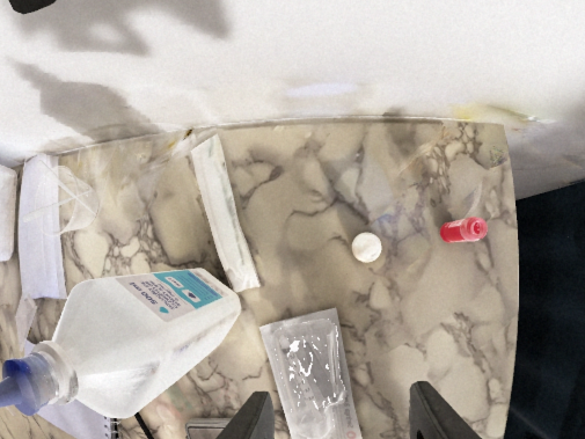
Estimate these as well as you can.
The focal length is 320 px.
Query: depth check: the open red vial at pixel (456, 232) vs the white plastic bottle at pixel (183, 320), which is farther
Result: the open red vial
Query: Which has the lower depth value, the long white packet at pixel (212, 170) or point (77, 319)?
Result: point (77, 319)
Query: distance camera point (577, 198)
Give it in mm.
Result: 506 mm
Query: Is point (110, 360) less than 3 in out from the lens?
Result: no
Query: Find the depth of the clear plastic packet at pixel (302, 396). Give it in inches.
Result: 9.7 in
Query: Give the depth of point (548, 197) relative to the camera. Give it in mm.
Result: 613 mm
